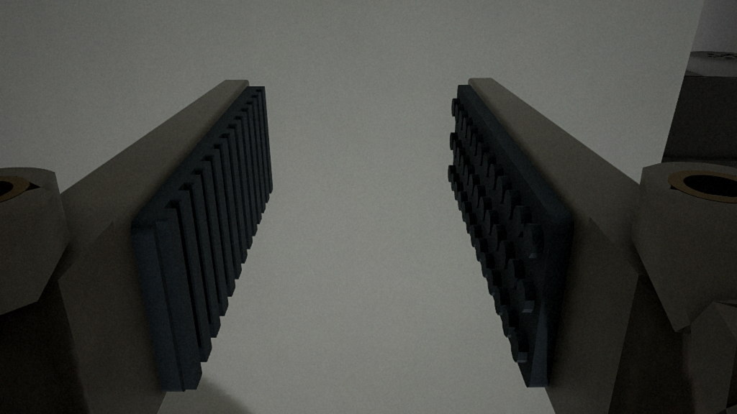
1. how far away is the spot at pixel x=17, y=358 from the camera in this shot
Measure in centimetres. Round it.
Maybe 4 cm.
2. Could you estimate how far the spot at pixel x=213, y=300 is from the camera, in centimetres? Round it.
The spot at pixel x=213, y=300 sits about 6 cm away.
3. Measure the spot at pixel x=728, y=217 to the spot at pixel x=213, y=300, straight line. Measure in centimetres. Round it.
Estimated: 5 cm.
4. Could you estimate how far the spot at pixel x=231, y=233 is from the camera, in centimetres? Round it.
Maybe 7 cm.
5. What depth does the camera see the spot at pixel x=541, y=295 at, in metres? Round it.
Maybe 0.05 m.
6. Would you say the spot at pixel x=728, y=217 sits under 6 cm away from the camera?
yes
